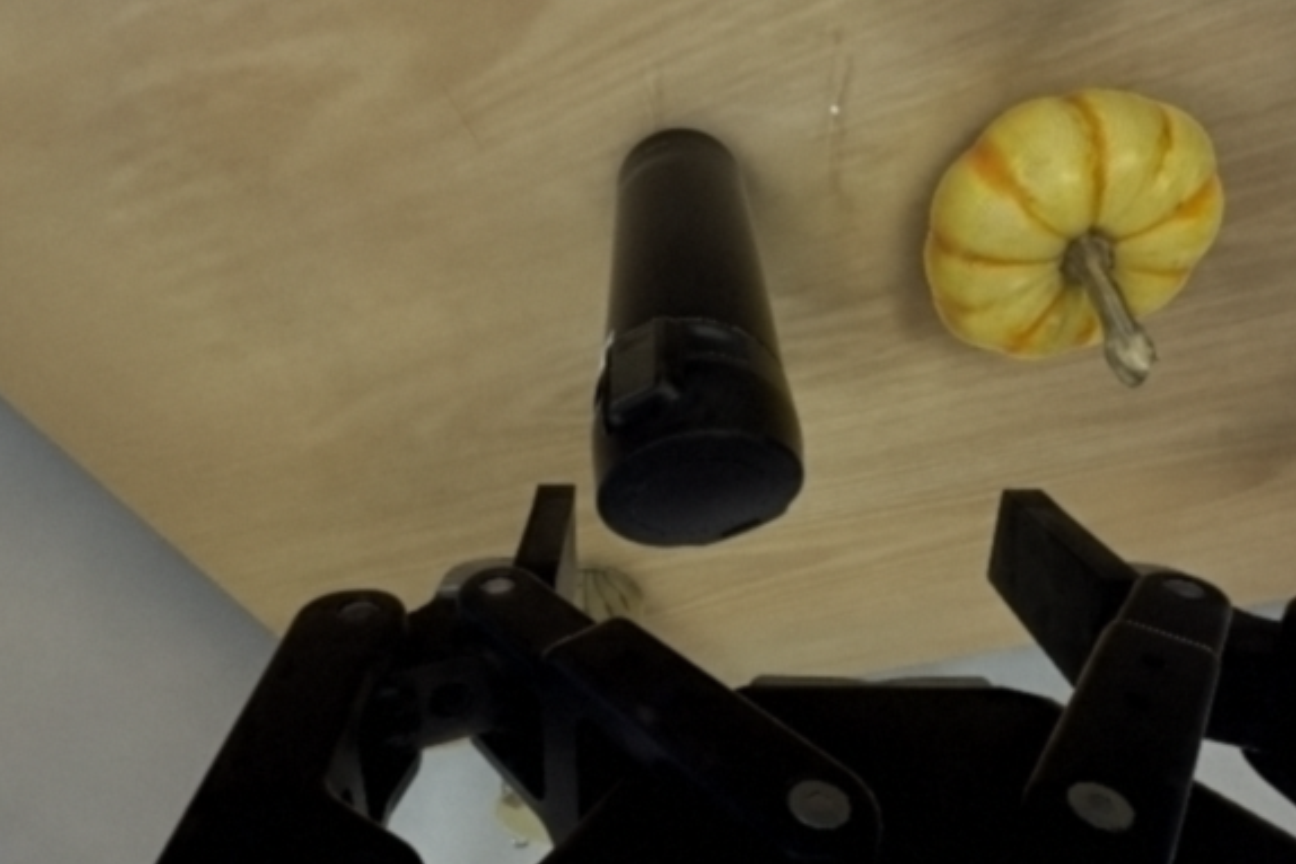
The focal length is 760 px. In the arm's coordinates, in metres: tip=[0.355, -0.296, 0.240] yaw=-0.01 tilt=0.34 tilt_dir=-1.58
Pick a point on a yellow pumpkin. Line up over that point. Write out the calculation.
Yellow pumpkin: pixel (1066, 177)
Where the gripper would land: (714, 120)
Gap right in the picture ≈ 0.142 m
Gap up in the picture ≈ -0.001 m
Picture right, in the arm's axes = (cos(yaw), sin(yaw)) = (cos(-0.01), sin(-0.01)) = (1.000, -0.010)
Picture up, in the arm's axes = (-sin(yaw), cos(yaw)) = (0.010, 1.000)
Move = gap right × picture right + gap up × picture up = 0.142 × (1.000, -0.010) + (-0.001) × (0.010, 1.000) = (0.142, -0.002) m
Goal = tip + move = (0.355, -0.296) + (0.142, -0.002) = (0.497, -0.298) m
Length of the move = √(0.142² + (-0.002)²) = 0.142 m
Lined up before moving (within 0.02 m)? 0.142 ≥ 0.02, so no
